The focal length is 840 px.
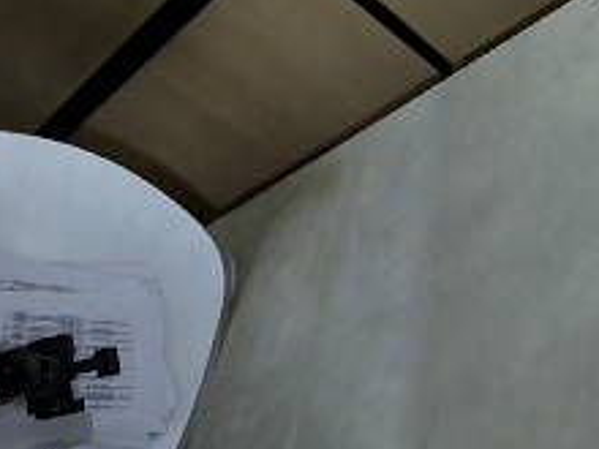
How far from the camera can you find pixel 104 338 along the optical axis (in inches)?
59.74

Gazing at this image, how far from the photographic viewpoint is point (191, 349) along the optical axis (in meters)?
1.612

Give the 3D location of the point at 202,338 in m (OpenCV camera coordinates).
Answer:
(-0.167, 0.211, 1.631)

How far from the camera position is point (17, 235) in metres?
1.511

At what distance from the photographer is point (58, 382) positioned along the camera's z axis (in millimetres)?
1336

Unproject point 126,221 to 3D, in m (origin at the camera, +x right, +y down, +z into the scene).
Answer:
(-0.297, -0.005, 1.625)

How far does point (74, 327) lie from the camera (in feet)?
4.910

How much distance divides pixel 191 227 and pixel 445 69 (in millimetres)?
576

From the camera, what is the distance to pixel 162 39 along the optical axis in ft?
6.056

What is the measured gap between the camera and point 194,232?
66.71 inches

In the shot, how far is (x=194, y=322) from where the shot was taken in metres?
1.633

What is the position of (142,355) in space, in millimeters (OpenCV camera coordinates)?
(-256, 225, 1544)

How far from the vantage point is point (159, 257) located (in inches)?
64.45
